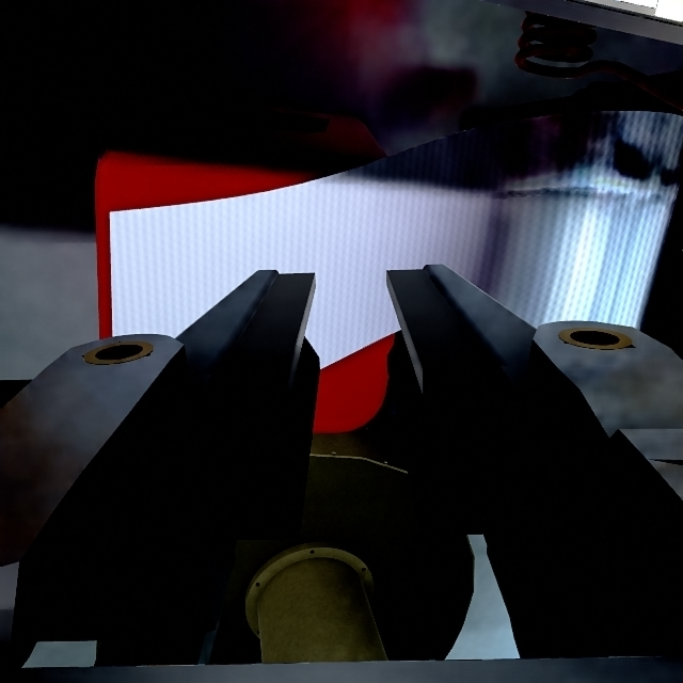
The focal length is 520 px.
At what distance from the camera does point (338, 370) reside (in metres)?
0.550

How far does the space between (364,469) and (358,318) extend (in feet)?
0.913

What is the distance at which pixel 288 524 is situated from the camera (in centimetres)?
6.2

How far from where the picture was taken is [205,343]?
6.4 centimetres

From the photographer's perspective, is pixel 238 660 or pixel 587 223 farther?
pixel 238 660

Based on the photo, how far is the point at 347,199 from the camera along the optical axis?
0.485 meters

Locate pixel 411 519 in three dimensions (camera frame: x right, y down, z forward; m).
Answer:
(0.103, 0.262, 0.769)

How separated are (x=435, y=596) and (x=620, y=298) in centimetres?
56.5

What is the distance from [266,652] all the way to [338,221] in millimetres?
535

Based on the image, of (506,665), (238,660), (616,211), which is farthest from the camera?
(238,660)

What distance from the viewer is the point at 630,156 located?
46.7 cm

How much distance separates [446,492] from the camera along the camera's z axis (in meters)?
0.061

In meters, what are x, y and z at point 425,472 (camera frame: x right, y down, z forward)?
(0.011, 0.017, 0.066)

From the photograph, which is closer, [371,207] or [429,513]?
[429,513]

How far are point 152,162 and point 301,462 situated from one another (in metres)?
0.440

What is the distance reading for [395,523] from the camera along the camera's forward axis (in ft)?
2.509

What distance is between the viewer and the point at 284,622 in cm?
65.5
